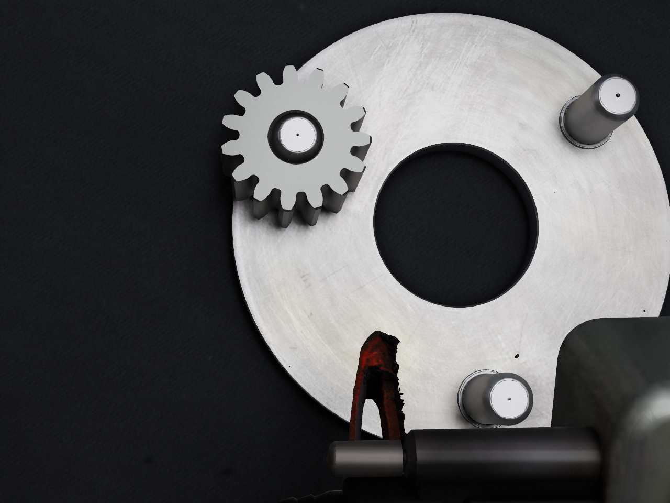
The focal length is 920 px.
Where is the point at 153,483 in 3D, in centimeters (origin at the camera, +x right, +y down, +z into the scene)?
(-5.3, 6.8, 27.1)

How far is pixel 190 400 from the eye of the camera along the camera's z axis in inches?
10.84

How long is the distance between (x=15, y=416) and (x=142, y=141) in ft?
0.298

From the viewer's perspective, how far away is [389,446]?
10.3 centimetres

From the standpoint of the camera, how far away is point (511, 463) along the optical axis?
0.331ft

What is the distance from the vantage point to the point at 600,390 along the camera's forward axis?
103 millimetres

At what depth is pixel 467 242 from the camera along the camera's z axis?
29.0 cm

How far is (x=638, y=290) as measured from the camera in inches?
11.18

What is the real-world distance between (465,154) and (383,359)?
0.348 feet

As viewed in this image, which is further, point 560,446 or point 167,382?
point 167,382

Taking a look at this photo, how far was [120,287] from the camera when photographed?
27.9cm

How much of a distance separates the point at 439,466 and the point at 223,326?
0.185 m

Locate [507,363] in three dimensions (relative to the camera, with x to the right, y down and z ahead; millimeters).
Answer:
(52, 34, 277)

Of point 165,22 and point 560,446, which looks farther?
point 165,22

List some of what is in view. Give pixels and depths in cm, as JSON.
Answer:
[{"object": "silver planetary gear", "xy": [252, 160], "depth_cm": 25.4}]

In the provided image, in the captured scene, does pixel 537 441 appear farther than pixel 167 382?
No

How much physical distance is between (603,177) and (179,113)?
135 mm

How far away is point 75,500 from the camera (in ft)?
0.880
